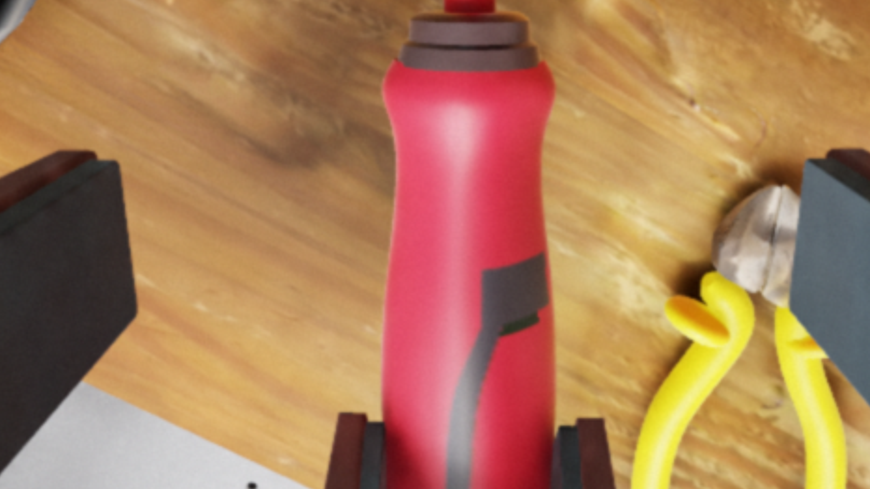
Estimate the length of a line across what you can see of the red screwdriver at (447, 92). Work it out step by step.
True size ≈ 2.5 cm
Opposite edges: (382, 92), (556, 92)
Size in pixels = 556 - 382 = 174 px
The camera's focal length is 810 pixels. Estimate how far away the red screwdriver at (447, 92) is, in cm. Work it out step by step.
Distance from the camera = focal length * true size / size in pixels = 810 * 2.5 / 174 = 11.6 cm
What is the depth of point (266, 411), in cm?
30.0
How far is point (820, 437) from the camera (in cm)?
29.3
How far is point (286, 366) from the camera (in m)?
0.295
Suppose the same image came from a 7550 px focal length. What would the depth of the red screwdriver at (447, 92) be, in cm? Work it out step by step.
Distance from the camera = focal length * true size / size in pixels = 7550 * 2.5 / 174 = 108.5 cm
